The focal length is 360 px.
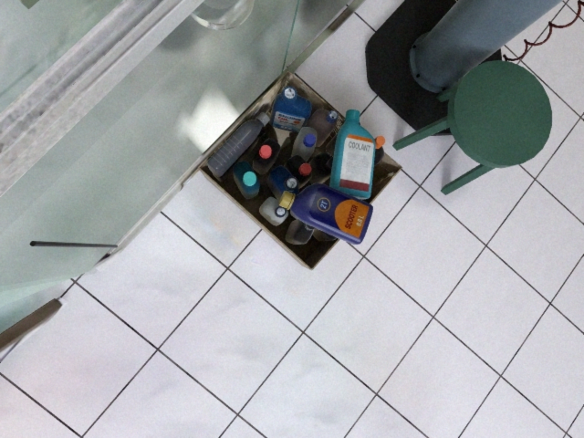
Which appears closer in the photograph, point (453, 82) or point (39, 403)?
point (39, 403)

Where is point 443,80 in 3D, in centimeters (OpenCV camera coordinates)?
(48.6, -44.5, 115.4)

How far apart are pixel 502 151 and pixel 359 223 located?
427mm

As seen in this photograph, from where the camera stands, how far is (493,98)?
92.5 cm

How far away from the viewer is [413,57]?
3.900 feet

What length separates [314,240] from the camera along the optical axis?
113.3cm

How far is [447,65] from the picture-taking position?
107.6 cm

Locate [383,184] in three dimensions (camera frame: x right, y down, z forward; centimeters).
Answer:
(26.3, -9.8, 103.0)

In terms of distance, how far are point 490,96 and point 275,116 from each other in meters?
0.573

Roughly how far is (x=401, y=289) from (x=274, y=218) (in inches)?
19.55

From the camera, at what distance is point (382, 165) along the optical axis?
1.082 meters

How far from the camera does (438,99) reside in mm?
1199

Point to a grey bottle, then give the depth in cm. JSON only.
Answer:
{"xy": [242, 142], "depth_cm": 93.0}

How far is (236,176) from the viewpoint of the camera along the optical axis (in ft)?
3.211

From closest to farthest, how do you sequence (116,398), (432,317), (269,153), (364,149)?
(364,149) < (269,153) < (116,398) < (432,317)

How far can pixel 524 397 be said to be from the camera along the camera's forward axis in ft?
3.931

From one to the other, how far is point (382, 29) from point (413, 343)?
1036 millimetres

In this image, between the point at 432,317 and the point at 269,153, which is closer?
the point at 269,153
